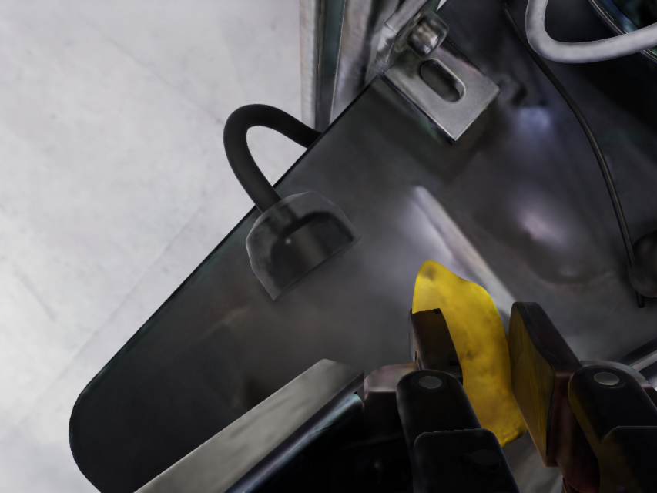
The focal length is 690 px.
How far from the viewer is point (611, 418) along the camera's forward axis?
0.363 feet

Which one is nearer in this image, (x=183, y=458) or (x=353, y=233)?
(x=183, y=458)

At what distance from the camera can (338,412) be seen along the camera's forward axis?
115mm

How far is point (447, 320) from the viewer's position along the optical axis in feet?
0.535

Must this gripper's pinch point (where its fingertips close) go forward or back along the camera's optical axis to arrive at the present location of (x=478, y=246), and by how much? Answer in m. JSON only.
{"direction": "forward", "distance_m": 0.052}

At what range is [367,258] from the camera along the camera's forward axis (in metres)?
0.220

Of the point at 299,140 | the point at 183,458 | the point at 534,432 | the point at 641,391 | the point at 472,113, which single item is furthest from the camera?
the point at 299,140

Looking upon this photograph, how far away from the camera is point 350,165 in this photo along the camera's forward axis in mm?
224

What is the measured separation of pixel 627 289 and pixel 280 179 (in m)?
0.116

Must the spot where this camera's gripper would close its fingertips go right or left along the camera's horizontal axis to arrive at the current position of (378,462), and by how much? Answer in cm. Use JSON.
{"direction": "left", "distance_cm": 2.7}

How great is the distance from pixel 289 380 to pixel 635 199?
0.410 feet

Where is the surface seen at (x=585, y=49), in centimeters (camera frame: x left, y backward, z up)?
(-5.9, -15.9, 4.5)

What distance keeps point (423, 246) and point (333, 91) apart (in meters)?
0.106

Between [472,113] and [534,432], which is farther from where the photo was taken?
[472,113]

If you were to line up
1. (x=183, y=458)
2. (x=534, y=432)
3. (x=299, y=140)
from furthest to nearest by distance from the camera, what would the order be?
(x=299, y=140) → (x=534, y=432) → (x=183, y=458)

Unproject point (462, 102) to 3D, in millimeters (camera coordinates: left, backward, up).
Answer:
(-42, -219, 45)

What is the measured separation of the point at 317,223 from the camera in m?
0.190

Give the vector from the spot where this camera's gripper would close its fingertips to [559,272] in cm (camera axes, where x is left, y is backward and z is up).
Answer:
(-3.8, -5.1, 1.5)

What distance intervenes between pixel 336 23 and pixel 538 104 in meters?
0.072

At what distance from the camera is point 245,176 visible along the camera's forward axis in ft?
0.676

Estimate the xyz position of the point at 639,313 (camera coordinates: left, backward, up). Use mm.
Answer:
(-98, -220, -21)

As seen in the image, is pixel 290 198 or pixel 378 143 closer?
pixel 290 198

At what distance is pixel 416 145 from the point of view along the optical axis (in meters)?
0.225

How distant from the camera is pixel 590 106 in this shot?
22.7 centimetres

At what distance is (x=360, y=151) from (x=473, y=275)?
54mm

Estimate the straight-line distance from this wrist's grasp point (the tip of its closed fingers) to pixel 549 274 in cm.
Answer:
6.3

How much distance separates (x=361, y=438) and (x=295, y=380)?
0.015 metres
